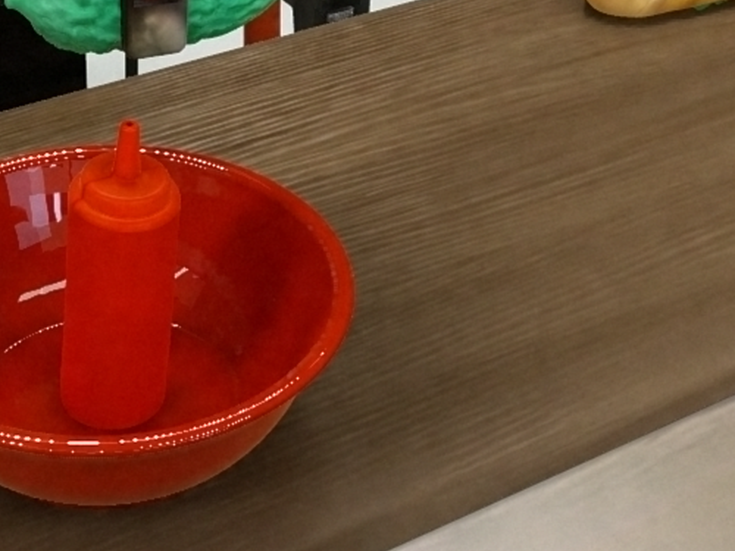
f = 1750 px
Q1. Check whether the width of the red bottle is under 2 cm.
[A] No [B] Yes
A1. A

